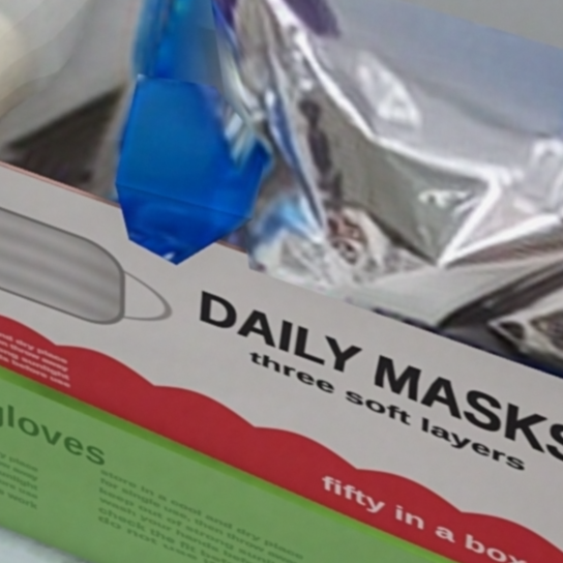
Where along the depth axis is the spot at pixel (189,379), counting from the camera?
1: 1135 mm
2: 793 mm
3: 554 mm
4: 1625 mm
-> 3
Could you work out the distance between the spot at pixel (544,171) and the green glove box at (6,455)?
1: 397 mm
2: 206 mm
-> 2
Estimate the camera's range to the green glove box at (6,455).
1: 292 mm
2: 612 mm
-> 2
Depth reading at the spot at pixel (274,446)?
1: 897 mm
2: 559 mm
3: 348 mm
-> 2
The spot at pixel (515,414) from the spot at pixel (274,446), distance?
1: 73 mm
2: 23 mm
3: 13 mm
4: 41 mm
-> 1
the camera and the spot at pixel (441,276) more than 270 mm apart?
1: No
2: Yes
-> 2
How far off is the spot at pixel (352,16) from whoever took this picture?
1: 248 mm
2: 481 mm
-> 2
